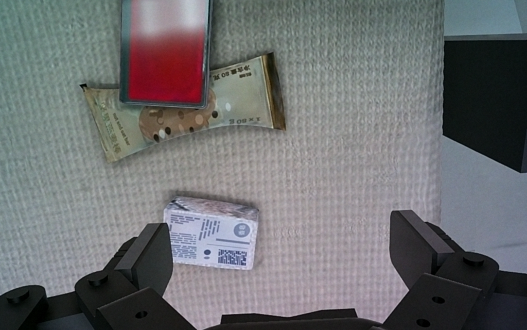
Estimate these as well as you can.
remaining gripper advance to the small white box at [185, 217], in millimetres? Number only. 217
In a straight line, how far is the beige snack packet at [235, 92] from the fingertips, in millimetres? Number only. 222
Need the left-right offset of the small white box wrt the fingertips. Measure in millimetres. Number only. Count right as positive. -86
Does pixel [306, 130] lie on the left-hand or right-hand side of the gripper? right
How far are you from pixel [248, 152]? Measure from the fingertips. Measure in millimetres. Number only. 252
